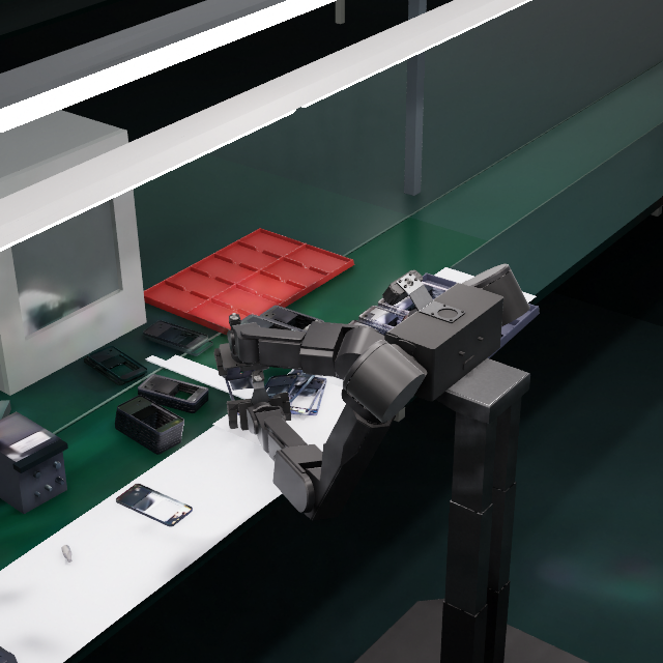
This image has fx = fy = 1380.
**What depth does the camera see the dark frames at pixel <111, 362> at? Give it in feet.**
11.5 feet.

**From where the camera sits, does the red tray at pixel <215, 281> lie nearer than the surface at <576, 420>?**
yep

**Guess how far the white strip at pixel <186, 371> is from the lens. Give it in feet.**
Approximately 11.5 feet.

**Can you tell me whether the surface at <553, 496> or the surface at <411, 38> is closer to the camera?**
The surface at <411, 38> is nearer.

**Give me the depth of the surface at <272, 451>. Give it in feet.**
Estimated at 9.8 feet.

